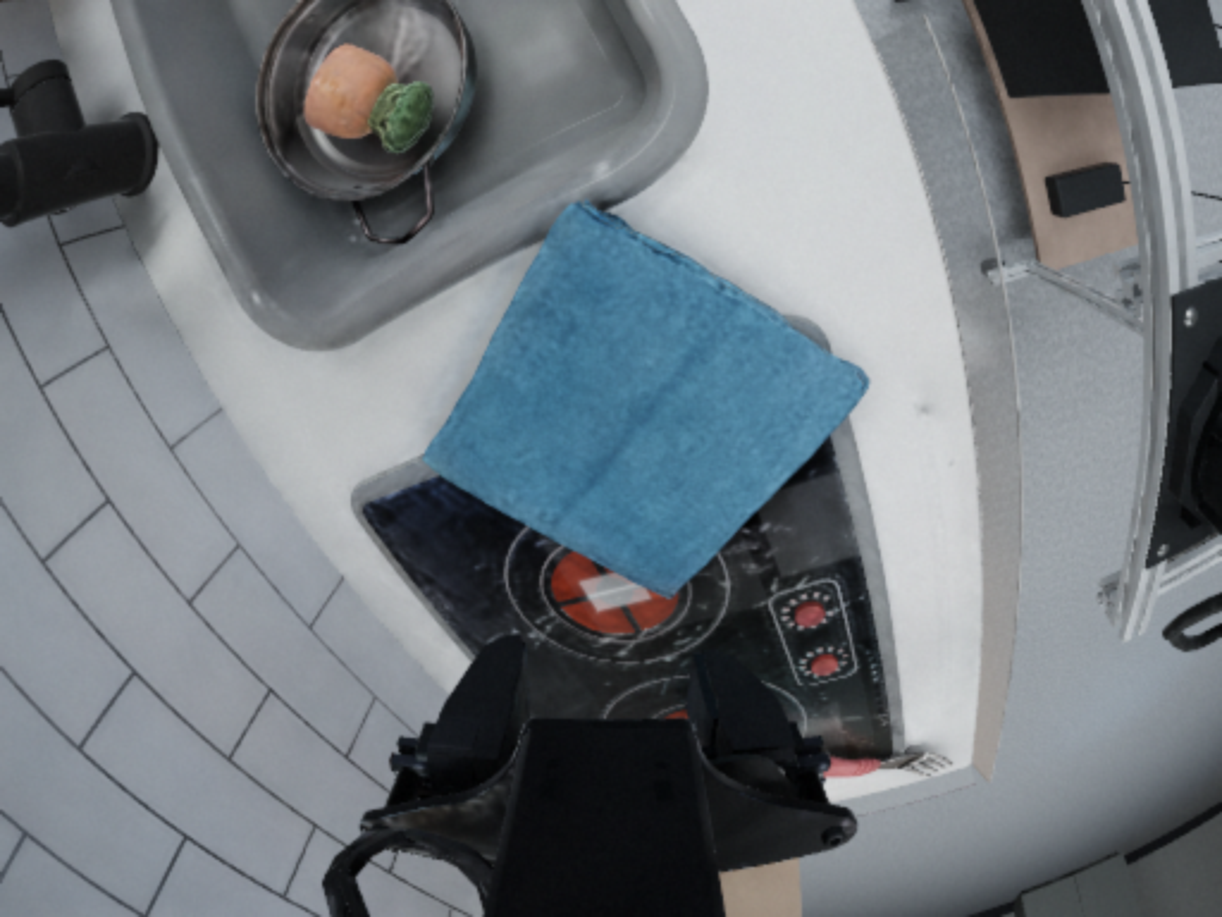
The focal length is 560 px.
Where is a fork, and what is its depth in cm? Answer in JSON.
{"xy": [862, 765], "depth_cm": 25.6}
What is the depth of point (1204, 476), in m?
0.14
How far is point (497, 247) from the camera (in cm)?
15.5
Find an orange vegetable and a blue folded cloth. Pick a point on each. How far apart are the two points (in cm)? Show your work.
Orange vegetable: at (356, 89), depth ≈ 15.9 cm
Blue folded cloth: at (640, 409), depth ≈ 17.0 cm
Offset across the image ≈ 15.8 cm
Depth offset = 17.0 - 15.9 = 1.1 cm
Distance = sqrt(offset across the image^2 + depth offset^2) = sqrt(15.8^2 + 1.1^2) = 15.8 cm
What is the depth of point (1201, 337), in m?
0.13
